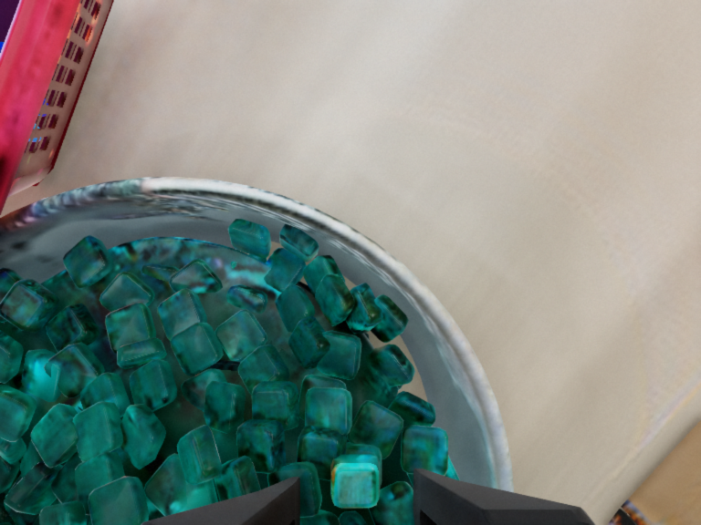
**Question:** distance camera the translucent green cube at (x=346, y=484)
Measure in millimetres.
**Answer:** 161 mm.

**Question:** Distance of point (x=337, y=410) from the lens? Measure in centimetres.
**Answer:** 17.1 cm.

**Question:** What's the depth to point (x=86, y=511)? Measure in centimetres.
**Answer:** 16.0 cm.

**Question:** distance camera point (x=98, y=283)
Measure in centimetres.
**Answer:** 19.7 cm.

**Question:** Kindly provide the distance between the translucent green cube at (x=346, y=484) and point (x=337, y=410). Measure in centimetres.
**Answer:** 2.3 cm.

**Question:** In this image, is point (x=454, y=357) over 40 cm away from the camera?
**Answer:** No.

